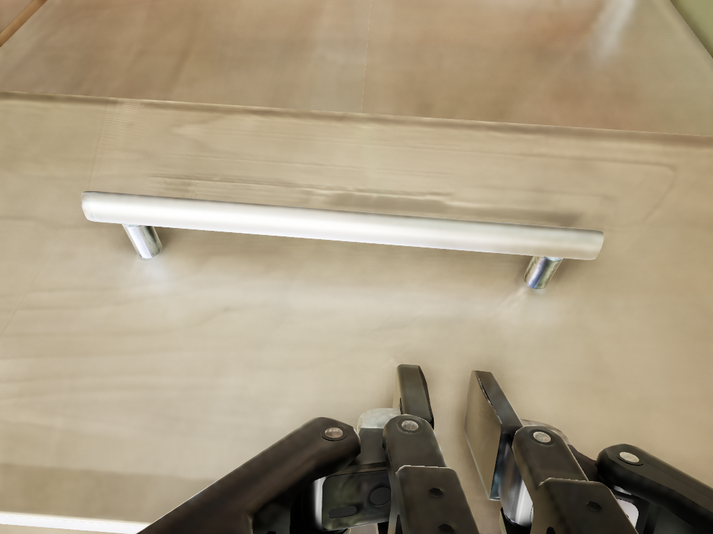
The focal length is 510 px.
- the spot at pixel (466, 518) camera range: 8 cm.
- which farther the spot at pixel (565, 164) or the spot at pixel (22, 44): The spot at pixel (22, 44).
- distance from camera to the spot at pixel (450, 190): 23 cm.
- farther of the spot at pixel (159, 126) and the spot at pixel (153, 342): The spot at pixel (159, 126).
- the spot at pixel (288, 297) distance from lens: 20 cm.
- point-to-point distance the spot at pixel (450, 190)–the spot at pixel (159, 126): 15 cm.
